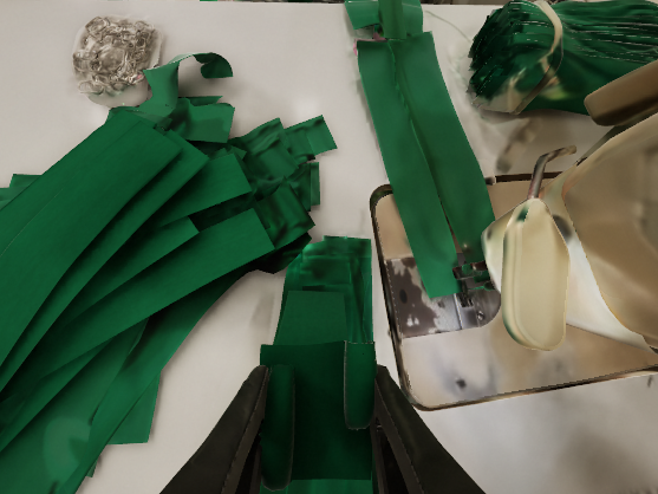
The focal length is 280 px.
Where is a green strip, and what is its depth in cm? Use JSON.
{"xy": [304, 431], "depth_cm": 9.2}
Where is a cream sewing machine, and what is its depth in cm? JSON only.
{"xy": [656, 220], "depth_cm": 8.8}
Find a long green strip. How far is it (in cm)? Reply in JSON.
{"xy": [422, 143], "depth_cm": 26.9}
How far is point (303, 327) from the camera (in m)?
0.163
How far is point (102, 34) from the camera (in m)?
0.259
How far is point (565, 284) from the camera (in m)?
0.105
